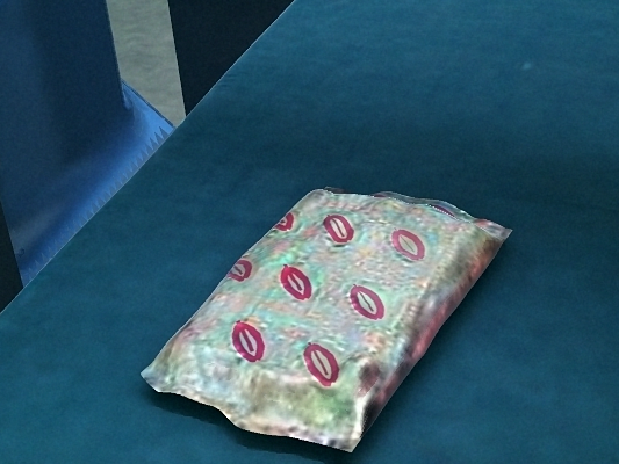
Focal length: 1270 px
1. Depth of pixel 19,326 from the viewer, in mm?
Approximately 522 millimeters
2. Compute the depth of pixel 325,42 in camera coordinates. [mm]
Approximately 708 millimeters
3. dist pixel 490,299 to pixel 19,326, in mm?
Approximately 193 millimeters
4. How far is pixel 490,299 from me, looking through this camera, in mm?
Approximately 512 millimeters
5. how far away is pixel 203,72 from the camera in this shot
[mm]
Approximately 1001 millimeters
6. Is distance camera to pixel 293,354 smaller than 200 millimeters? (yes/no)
No
